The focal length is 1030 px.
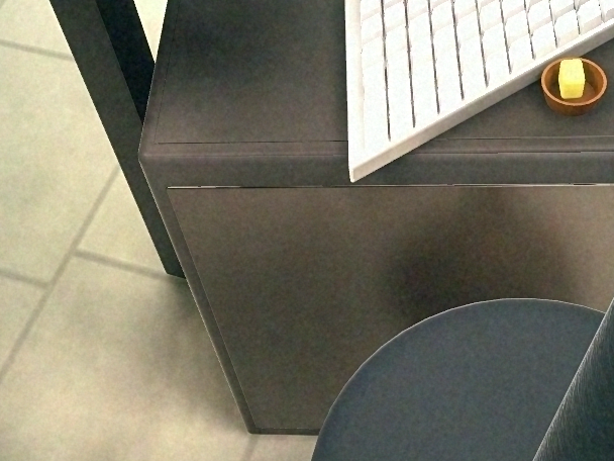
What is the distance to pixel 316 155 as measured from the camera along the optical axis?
689mm

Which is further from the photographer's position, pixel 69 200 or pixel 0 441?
pixel 69 200

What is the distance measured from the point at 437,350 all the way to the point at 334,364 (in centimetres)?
32.1

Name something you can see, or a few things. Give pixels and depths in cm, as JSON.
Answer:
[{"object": "yellow block", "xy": [569, 85], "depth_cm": 67.2}]

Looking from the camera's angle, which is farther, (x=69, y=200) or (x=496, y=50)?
(x=69, y=200)

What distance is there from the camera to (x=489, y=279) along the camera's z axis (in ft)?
2.633

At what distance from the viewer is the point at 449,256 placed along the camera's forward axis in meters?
0.778

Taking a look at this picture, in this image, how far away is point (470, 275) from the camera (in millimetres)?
799

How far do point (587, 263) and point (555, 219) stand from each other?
0.066 meters

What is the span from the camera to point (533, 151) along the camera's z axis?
67.2 cm

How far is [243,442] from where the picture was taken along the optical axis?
111.8 centimetres

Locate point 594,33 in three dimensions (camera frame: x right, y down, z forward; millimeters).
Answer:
(194, -133, 695)

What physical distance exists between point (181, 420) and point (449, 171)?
0.566m

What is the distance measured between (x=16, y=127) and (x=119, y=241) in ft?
0.834

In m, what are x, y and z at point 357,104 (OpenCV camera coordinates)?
(0.034, -0.084, 0.682)

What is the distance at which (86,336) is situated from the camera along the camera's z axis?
1.211 meters

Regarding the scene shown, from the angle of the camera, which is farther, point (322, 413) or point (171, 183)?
point (322, 413)

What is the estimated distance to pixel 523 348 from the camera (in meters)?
0.631
